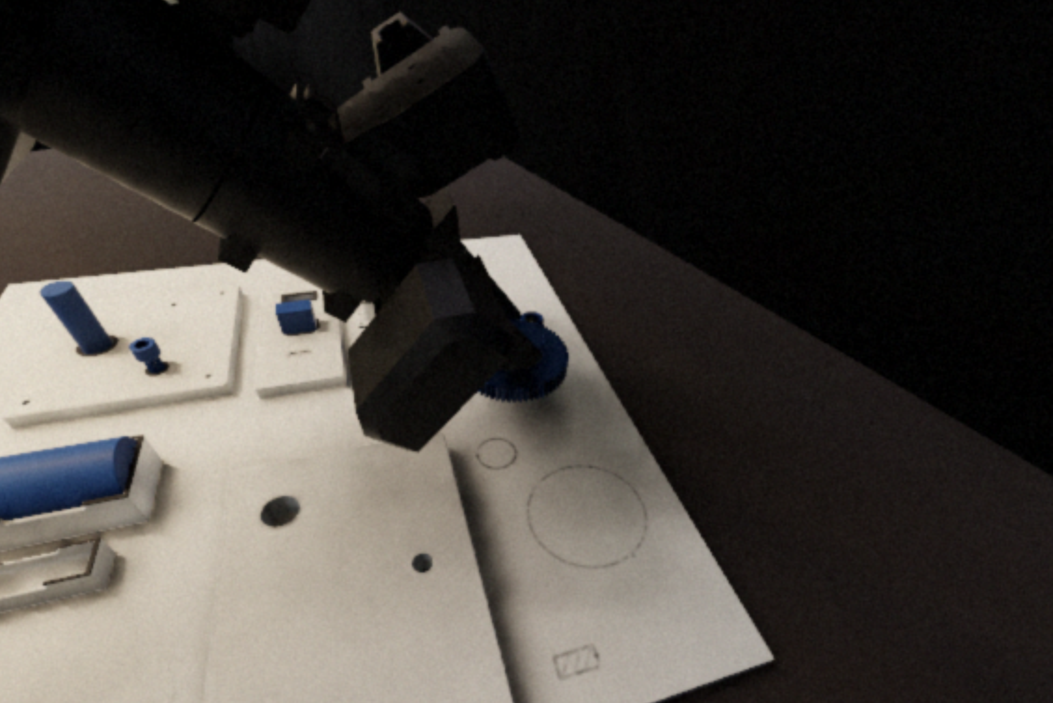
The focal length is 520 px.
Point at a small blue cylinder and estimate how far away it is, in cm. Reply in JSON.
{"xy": [66, 301], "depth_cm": 28.8}
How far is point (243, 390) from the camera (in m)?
0.310
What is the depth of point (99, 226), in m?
0.446
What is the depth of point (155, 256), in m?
0.419
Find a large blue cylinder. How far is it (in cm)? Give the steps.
Pixel: (94, 470)
Edge pixels: (42, 449), (52, 512)
Apparent span = sqrt((52 - 42)^2 + (512 - 449)^2) = 64 px
True span: about 2.9 cm
Depth = focal length * true span / apparent span = 520 * 2.9 / 64 = 23.6 cm
